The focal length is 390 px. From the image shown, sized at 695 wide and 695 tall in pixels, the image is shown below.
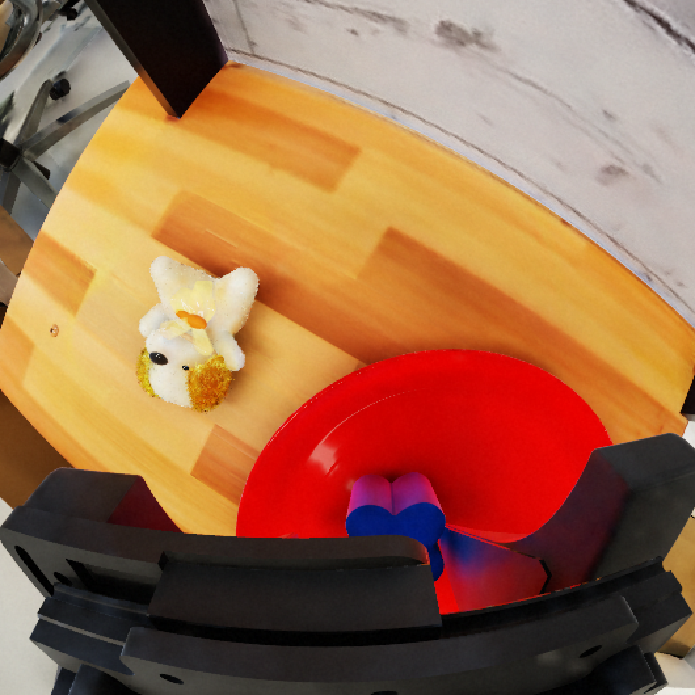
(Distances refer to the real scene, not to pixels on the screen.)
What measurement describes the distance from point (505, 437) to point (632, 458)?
0.126 metres

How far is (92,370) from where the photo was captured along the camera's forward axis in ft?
0.587

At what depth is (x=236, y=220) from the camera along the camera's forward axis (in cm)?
17.5

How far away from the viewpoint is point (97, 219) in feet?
0.593

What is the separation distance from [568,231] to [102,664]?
0.216 meters

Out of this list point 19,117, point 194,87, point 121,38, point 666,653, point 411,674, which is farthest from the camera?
point 19,117

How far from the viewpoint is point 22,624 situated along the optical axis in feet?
2.585

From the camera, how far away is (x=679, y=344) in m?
0.160

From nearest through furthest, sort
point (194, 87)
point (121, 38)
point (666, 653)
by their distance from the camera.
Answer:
point (121, 38)
point (194, 87)
point (666, 653)

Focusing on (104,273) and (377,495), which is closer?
(377,495)

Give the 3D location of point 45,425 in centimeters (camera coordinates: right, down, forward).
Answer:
(-18.1, 4.6, 18.1)

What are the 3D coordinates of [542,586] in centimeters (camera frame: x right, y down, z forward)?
(3.7, 4.7, 5.9)

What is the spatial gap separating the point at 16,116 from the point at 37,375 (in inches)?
57.64

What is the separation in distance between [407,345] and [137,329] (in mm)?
133

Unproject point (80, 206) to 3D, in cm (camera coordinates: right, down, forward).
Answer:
(-15.8, -8.2, 18.2)

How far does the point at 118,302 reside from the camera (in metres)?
0.179

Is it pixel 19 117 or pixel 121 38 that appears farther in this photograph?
pixel 19 117

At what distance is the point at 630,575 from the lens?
1.29 inches

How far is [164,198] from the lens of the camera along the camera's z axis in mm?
178

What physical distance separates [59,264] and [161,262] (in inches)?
4.20

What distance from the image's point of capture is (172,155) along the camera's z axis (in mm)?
179

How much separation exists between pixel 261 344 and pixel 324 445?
0.053m
